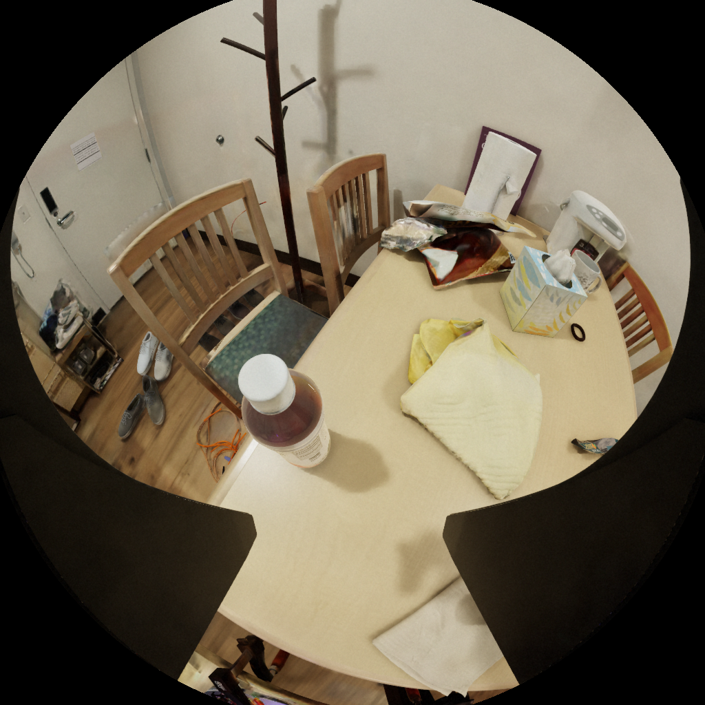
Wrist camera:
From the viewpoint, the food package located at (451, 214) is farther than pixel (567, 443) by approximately 10.9 cm.
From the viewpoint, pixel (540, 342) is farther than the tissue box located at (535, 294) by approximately 6.6 cm.
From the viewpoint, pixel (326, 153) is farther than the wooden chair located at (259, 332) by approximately 14.4 cm.
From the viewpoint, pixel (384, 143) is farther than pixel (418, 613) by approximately 58.6 cm.
